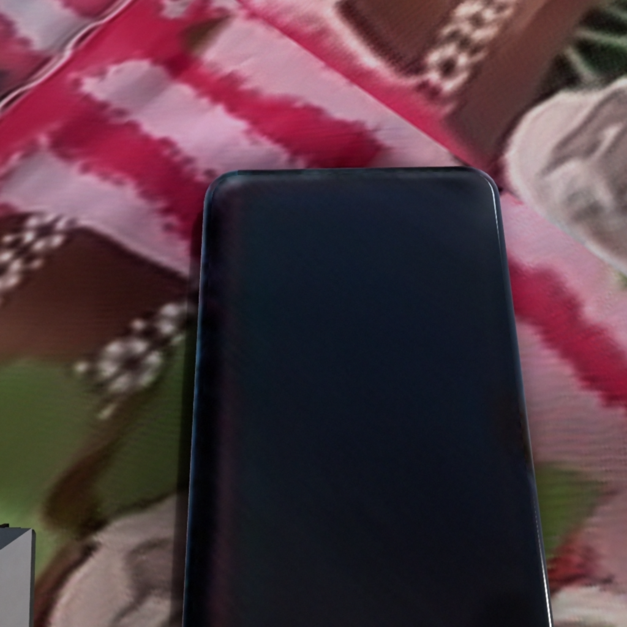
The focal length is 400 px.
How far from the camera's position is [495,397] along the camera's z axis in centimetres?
9.3

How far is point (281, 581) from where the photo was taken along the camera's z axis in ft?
0.278

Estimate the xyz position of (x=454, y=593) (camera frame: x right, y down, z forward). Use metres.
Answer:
(0.029, 0.058, 0.084)

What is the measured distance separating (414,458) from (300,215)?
64 mm

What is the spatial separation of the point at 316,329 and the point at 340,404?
0.018 meters

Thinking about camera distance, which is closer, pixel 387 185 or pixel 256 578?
pixel 256 578

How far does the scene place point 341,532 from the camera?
3.42 inches

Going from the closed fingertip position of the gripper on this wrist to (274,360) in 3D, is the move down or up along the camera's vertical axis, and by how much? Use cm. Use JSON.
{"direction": "up", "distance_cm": 3.3}

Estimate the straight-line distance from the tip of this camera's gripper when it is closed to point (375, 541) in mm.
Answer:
11

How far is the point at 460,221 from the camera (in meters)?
0.103

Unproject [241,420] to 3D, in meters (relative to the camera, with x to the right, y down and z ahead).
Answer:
(-0.016, 0.025, 0.092)

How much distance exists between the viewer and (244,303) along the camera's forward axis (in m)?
0.098

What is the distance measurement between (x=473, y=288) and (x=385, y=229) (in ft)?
0.085

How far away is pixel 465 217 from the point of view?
0.338 ft

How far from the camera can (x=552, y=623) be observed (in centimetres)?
8.3

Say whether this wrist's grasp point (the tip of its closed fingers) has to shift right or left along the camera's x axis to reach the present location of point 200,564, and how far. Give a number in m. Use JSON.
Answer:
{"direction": "left", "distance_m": 0.033}

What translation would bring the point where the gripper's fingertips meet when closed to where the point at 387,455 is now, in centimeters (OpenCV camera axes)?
(0.7, -1.3, 1.4)

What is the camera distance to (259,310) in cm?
9.8

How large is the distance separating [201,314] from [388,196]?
0.056 metres

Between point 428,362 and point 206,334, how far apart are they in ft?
0.175

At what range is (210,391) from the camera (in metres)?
0.094

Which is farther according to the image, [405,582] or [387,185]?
[387,185]

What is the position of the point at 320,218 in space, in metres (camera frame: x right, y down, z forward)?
(0.002, -0.024, 0.103)

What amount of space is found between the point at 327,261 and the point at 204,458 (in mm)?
54
